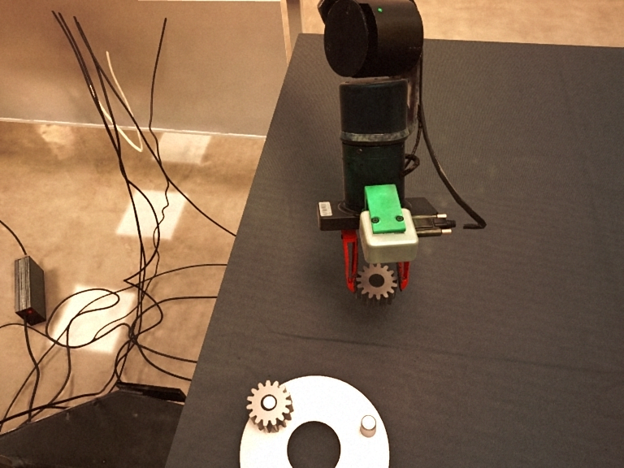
I need the actual distance from the point at 177,67 to the silver planetary gear at 377,293, not the on-screen one.
Answer:
approximately 1.03 m
In the actual world, the charger at 35,292 is how far from the point at 11,223?
Answer:
approximately 0.42 m
I want to know how far the charger at 35,292 is from the camera.
Answer:
approximately 1.56 m
Could you check which is nearer to the camera, the point at 145,448 or the silver planetary gear at 377,293?
Answer:
the silver planetary gear at 377,293
Which sits further from the lens, the point at 152,25 or the point at 402,401?
Answer:
the point at 152,25
Quick check: how far is the point at 402,401 from the point at 23,60?
Answer:
approximately 1.39 m
Estimate the real-world distance between the point at 31,164 and the point at 152,25.
Answer:
approximately 1.14 m
